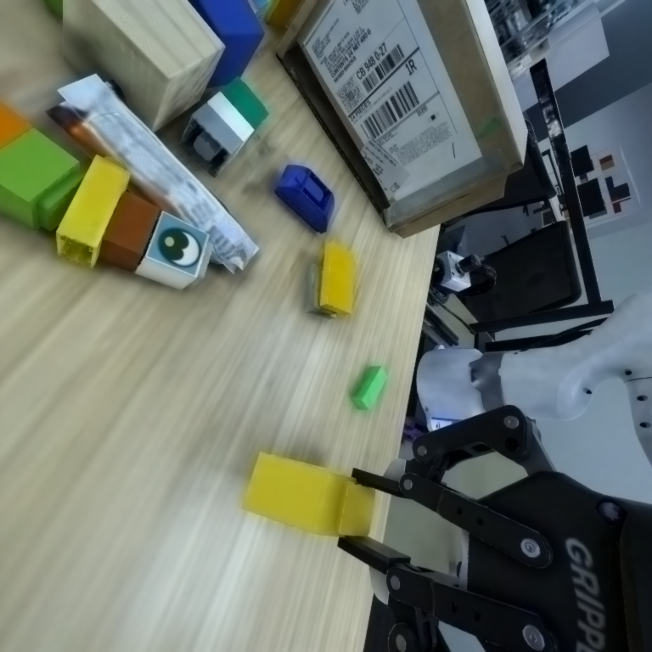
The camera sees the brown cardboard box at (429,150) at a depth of 30.2 cm.
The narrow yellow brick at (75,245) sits 16.0 cm from the camera.
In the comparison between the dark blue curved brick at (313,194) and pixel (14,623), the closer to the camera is pixel (14,623).
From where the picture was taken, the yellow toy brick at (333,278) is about 25.8 cm away.
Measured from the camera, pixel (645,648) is 7.0 cm away.
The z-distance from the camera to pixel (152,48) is 15.7 cm.
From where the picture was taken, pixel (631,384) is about 36.7 cm away.
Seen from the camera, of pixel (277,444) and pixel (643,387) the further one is pixel (643,387).
